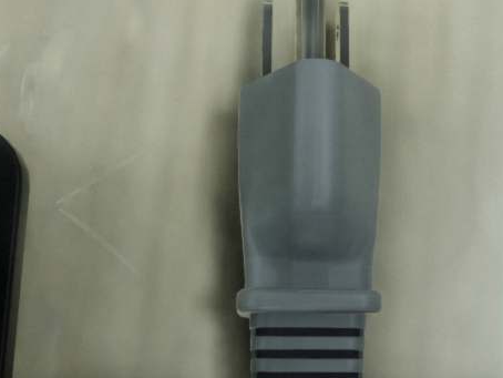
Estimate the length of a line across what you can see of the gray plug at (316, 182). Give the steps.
Real size ≈ 2.2 cm
Opposite edges: (238, 182), (381, 182)
Size in pixels = 381 - 238 = 143 px
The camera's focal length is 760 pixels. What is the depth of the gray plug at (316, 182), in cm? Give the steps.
Depth = focal length * real size / size in pixels = 760 * 2.2 / 143 = 11.7 cm
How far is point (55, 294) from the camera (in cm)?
12.5
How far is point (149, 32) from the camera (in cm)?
13.6
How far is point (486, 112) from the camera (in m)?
0.133
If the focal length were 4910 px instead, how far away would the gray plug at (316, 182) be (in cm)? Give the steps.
Depth = focal length * real size / size in pixels = 4910 * 2.2 / 143 = 75.5 cm
